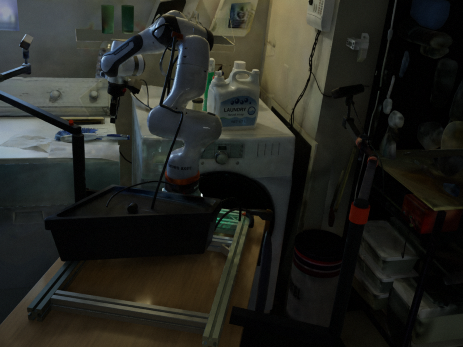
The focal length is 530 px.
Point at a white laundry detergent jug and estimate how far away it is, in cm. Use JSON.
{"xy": [240, 107], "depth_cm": 232.8}
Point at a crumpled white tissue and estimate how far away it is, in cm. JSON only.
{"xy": [21, 142], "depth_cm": 224.5}
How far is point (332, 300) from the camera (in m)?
2.54
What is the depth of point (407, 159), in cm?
239.8
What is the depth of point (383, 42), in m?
2.29
